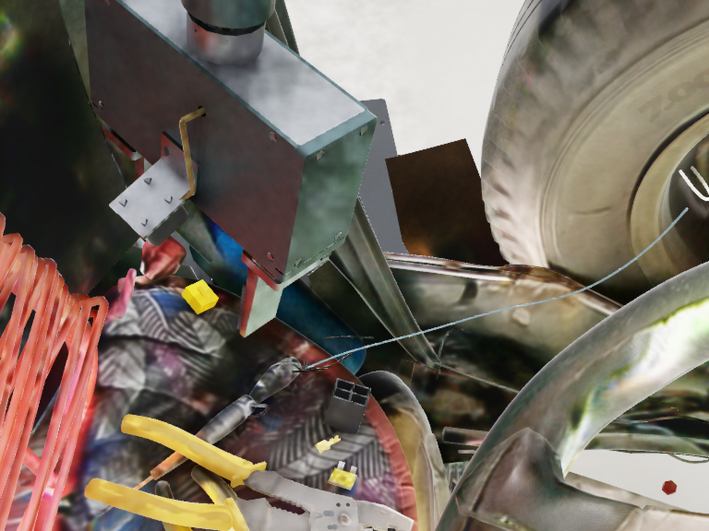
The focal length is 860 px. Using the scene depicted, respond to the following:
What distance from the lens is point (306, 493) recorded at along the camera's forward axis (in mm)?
618

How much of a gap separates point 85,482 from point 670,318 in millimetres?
455

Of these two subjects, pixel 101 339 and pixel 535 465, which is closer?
pixel 535 465

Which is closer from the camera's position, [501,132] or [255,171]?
[255,171]

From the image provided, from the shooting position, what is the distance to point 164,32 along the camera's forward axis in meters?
0.38

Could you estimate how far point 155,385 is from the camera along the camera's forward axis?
0.68 meters

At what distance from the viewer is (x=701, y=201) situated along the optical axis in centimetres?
93.0

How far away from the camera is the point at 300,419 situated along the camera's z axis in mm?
672

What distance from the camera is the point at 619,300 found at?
3.116ft

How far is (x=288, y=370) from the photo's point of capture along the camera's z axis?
683mm

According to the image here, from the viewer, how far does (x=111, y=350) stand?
698 mm

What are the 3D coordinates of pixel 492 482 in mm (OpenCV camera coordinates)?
(69, 108, 427)

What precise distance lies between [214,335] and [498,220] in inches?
14.41

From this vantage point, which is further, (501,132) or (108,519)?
(501,132)

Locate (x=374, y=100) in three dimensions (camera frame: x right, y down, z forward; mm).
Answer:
(37, -311, 1614)

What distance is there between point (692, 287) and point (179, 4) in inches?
10.48

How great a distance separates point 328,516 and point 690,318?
317 mm

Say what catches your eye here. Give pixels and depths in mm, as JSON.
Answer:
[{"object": "black connector block", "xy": [354, 404], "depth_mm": 650}, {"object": "yellow connector", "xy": [198, 290], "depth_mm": 710}, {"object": "yellow handled crimping pliers", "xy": [331, 508], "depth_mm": 612}, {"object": "small yellow fuse", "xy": [336, 477], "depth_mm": 636}]
